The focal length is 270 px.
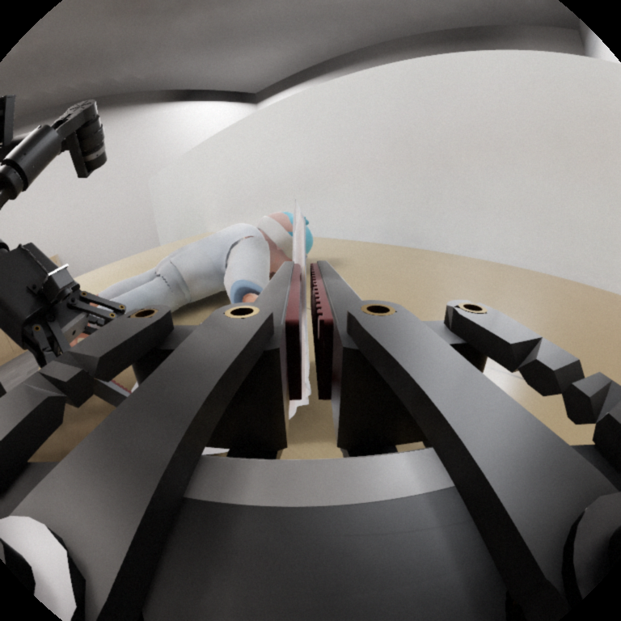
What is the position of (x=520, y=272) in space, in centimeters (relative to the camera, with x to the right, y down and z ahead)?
(43.1, -7.7, 44.4)

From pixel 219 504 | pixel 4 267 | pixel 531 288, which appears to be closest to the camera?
pixel 219 504

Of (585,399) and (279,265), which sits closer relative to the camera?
(585,399)

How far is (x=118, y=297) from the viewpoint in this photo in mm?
351

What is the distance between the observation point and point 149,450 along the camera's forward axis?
0.054ft

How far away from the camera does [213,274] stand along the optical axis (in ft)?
1.374

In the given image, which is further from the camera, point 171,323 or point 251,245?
point 251,245

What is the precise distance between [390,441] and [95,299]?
0.975 feet

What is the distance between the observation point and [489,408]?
20 mm

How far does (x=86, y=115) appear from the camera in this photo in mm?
289

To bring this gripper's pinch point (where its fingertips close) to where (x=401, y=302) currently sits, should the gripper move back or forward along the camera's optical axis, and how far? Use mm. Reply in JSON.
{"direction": "forward", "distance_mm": 253}

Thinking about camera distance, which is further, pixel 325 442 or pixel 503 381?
pixel 503 381

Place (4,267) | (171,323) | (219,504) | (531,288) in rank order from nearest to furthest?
1. (219,504)
2. (171,323)
3. (4,267)
4. (531,288)

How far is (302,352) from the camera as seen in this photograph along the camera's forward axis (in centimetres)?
15.3

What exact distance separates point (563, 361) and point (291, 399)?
5.7 cm

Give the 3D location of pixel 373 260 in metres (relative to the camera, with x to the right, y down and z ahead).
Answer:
(0.135, -0.107, 0.572)

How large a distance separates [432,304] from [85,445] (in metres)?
0.397

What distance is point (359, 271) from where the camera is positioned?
1.695ft

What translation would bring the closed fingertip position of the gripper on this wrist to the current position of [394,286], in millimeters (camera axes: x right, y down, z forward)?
(139, -28, 309)

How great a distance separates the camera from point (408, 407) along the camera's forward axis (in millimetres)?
27

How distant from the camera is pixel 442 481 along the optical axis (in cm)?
1.8

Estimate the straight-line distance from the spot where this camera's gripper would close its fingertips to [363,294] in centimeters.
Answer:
30.3

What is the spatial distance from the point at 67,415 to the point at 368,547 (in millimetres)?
351

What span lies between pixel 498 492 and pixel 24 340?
0.299 metres

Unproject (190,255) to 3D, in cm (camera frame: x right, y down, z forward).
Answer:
(-19.8, -9.0, 41.6)

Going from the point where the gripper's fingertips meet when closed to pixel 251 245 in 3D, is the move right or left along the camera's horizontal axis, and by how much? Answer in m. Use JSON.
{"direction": "left", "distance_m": 0.091}

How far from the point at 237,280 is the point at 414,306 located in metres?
0.244
